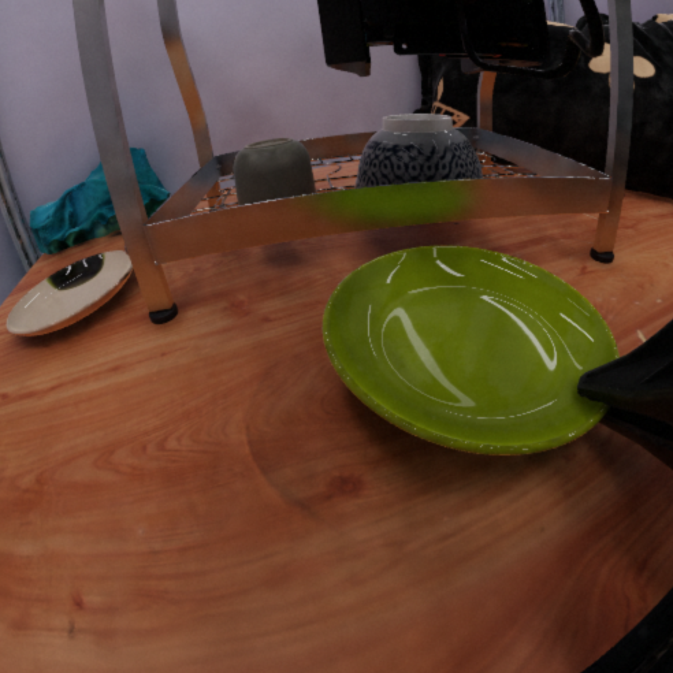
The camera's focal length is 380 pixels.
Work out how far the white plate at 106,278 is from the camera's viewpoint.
35 centimetres
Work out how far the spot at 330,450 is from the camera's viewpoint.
17 centimetres
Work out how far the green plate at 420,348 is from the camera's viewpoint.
18 centimetres
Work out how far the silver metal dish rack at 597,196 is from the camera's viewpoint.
24 centimetres
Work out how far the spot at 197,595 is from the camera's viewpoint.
12 centimetres
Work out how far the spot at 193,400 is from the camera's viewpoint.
20 centimetres
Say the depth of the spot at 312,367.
22 centimetres
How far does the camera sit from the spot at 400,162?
26 centimetres
